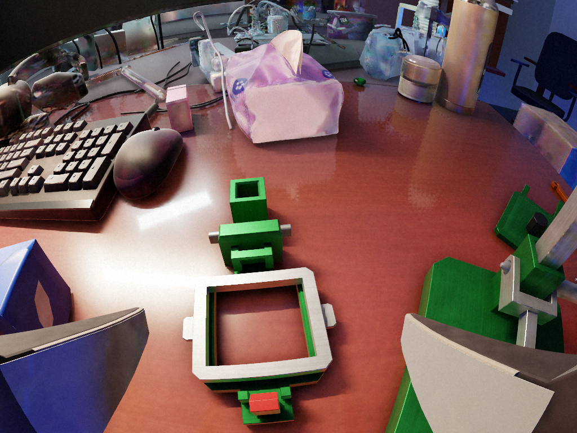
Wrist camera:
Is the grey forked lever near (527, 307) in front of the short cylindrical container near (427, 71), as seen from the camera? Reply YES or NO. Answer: YES
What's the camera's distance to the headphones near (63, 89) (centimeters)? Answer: 32.3 cm
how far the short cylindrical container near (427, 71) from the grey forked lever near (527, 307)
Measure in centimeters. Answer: 36.1 cm
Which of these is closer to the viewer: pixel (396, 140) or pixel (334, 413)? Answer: Pixel (334, 413)
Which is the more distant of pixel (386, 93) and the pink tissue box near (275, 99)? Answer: Pixel (386, 93)
